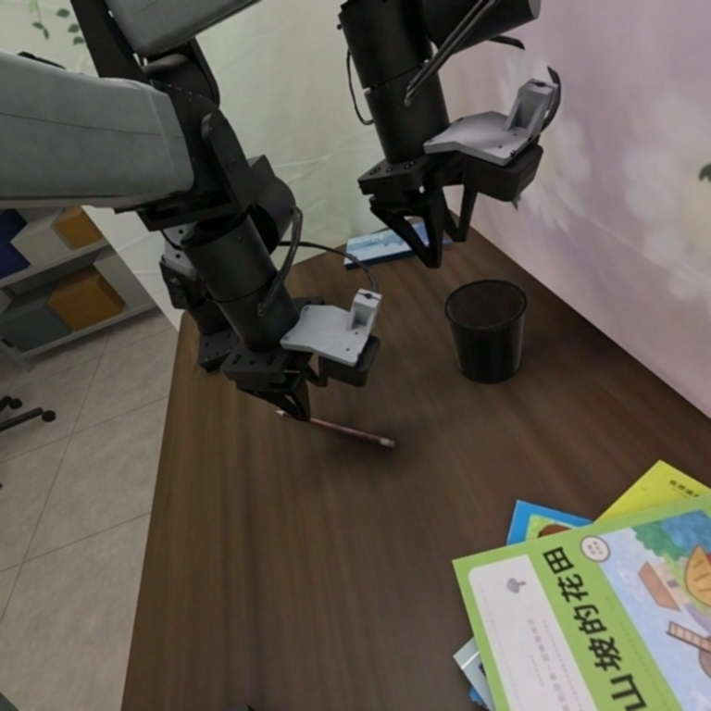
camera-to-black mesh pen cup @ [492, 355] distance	0.445 m
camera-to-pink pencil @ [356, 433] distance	0.477 m
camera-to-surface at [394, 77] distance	0.288 m
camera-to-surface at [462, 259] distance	0.683 m
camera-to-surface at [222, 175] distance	0.253 m
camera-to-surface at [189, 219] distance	0.279 m
